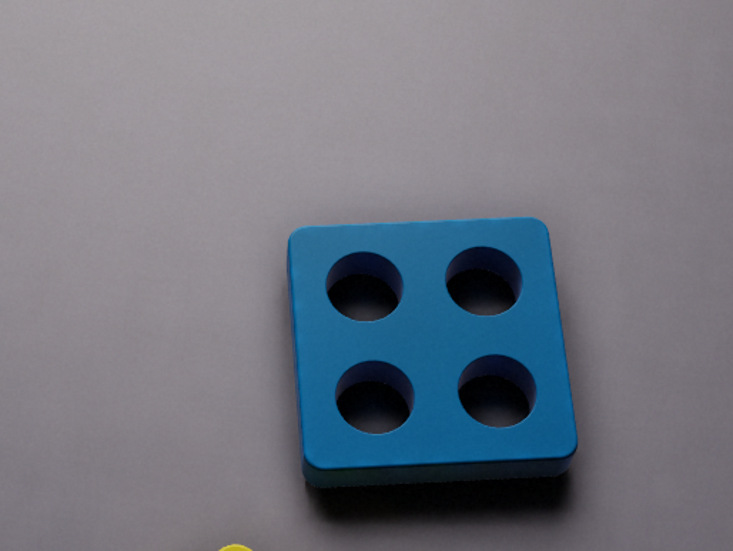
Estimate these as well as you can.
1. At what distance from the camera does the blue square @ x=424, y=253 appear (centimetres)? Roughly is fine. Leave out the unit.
34
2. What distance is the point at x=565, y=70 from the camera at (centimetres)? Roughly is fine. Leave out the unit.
37
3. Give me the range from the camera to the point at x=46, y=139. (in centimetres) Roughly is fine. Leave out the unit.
36
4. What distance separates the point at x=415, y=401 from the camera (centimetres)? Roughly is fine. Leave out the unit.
33
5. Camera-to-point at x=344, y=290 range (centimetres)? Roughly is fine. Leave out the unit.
35
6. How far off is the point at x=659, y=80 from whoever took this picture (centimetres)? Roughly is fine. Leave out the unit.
37
